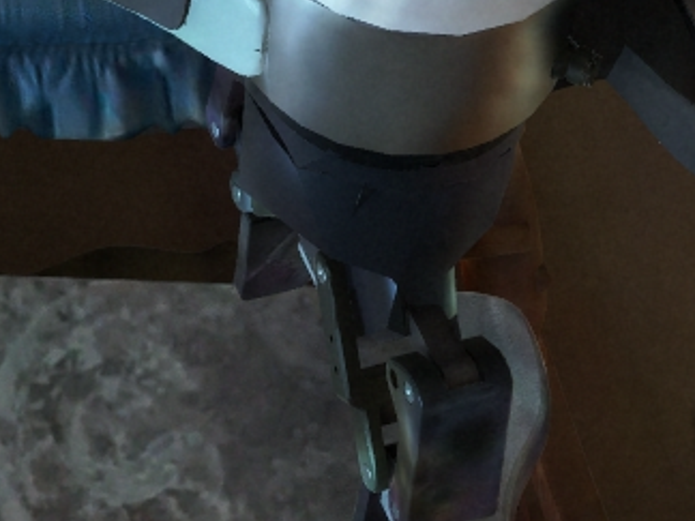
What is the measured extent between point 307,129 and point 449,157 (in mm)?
36

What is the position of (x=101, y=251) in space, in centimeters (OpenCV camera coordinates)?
(-11.3, -0.4, 200.1)

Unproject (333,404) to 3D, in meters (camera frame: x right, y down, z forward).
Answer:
(-0.005, 0.053, 1.600)

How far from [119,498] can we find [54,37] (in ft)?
0.967

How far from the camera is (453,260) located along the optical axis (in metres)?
1.131

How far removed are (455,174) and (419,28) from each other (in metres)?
0.070

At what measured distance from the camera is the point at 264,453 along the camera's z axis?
1.586 metres

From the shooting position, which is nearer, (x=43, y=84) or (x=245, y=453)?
(x=245, y=453)

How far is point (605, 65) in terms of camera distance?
3.617 feet

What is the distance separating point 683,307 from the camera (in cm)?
230.4

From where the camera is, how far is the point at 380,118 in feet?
3.495

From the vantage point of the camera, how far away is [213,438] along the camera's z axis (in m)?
1.589

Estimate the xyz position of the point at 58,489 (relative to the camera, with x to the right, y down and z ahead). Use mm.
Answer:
(-104, 83, 1574)

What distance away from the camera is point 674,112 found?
3.599 ft

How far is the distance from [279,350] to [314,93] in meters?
0.552

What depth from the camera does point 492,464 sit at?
1144mm

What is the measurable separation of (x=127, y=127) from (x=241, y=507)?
28.2 cm

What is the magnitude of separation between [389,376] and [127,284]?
50.2 centimetres

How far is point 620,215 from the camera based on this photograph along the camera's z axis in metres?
2.338
